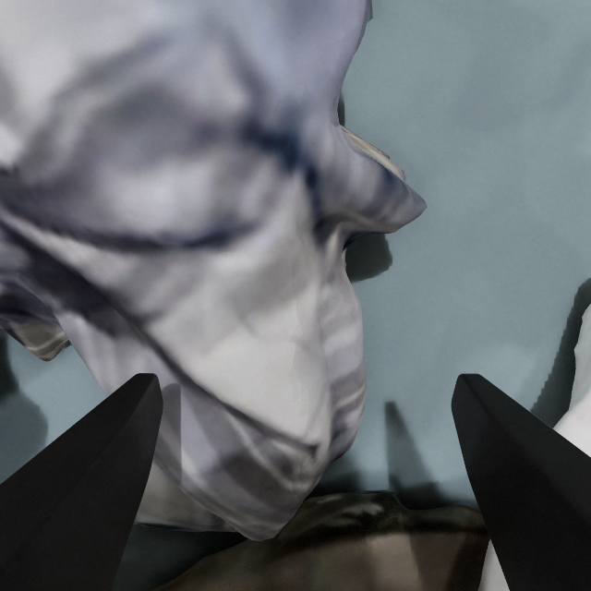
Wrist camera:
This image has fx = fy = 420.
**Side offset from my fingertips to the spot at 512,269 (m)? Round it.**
right 0.09m

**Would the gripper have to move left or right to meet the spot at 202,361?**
left

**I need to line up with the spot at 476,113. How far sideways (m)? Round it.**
right 0.07m

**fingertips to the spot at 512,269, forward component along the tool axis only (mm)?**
84mm

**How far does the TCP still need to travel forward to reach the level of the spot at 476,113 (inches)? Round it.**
5in

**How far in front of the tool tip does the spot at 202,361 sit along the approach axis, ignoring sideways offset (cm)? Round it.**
1cm

